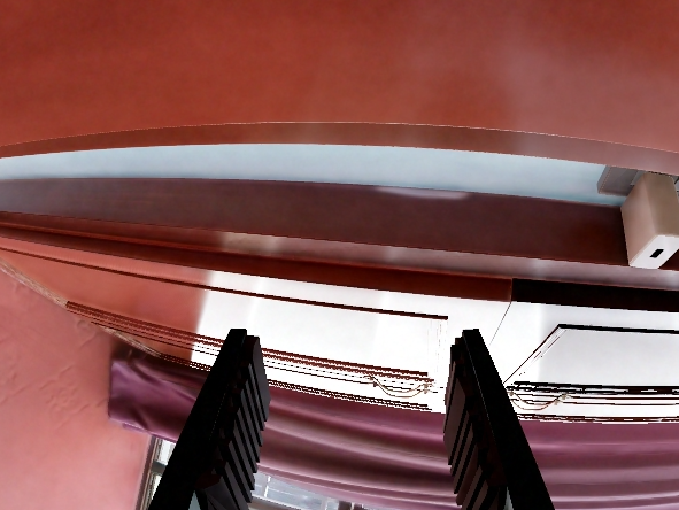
The white charger plug @ (x=662, y=226) is how far from the camera?
=> It's roughly 8.4 in from the lens.
Tell me which of the cupboard @ (x=361, y=330) and the spot at pixel (x=383, y=311) sits nearer to the lens.
=> Going with the spot at pixel (x=383, y=311).
Given the spot at pixel (x=305, y=309) and the spot at pixel (x=627, y=74), return the one closer to the camera.
=> The spot at pixel (x=627, y=74) is the nearer one.
How far is the spot at pixel (x=617, y=368) from me, looking through this camera?
=> 18.9 in or so.
